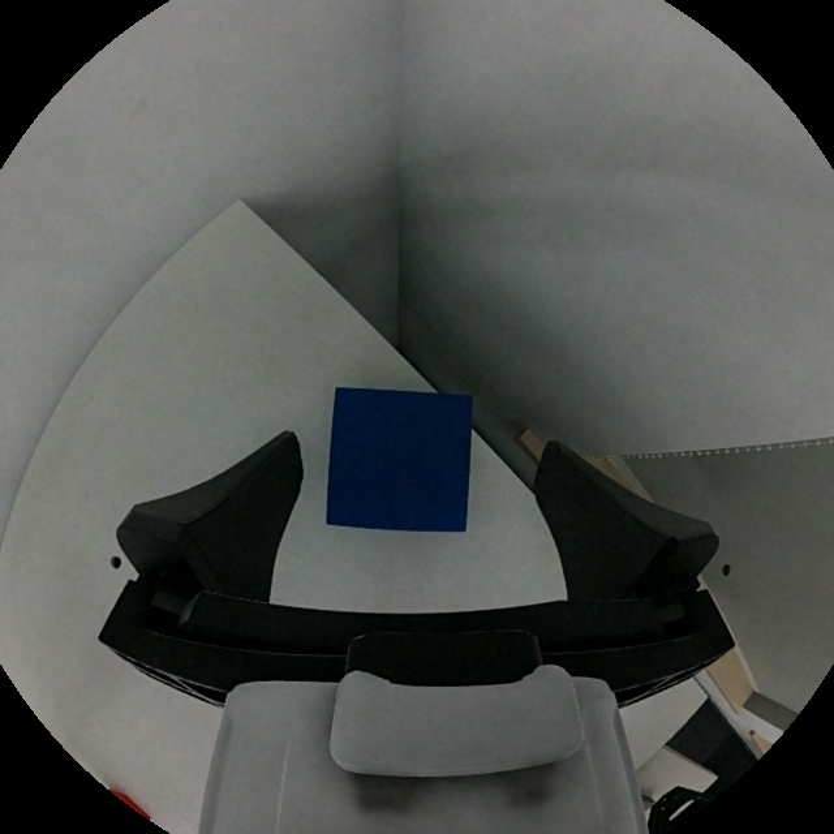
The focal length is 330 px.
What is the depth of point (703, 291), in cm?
14.3
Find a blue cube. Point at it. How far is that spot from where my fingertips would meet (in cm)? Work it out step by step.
Where the fingertips would meet: at (419, 465), depth ≈ 12.1 cm
Blue cube: at (408, 439), depth ≈ 11.7 cm
Ahead = object depth − fingertip depth = 11.7 − 12.1 = -0.4 cm
Right of the fingertips ≈ -0.4 cm
Down from the fingertips ≈ -1.0 cm
Distance = √(ahead² + right² + down²) = √((-0.4)² + (-0.4)² + (-1.0)²) = 1.1 cm
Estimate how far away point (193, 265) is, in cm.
17.4
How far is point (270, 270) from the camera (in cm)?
17.5
